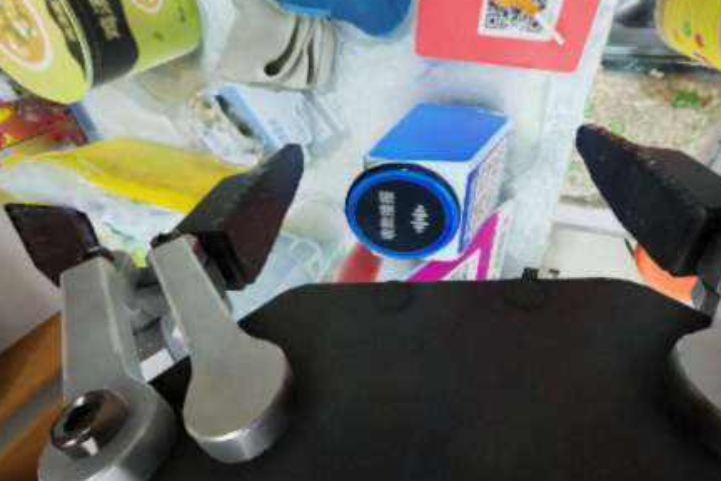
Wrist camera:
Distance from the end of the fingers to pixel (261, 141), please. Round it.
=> about 0.23 m
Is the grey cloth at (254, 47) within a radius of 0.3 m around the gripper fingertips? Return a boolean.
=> true
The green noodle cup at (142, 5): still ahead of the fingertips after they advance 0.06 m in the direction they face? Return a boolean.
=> true
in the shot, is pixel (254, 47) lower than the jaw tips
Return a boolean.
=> false
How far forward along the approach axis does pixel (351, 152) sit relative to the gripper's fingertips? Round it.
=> about 0.17 m
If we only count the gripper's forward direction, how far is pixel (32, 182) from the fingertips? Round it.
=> about 0.11 m
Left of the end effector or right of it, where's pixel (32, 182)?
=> left
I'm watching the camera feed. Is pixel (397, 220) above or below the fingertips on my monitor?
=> below
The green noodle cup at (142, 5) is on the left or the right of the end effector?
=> left
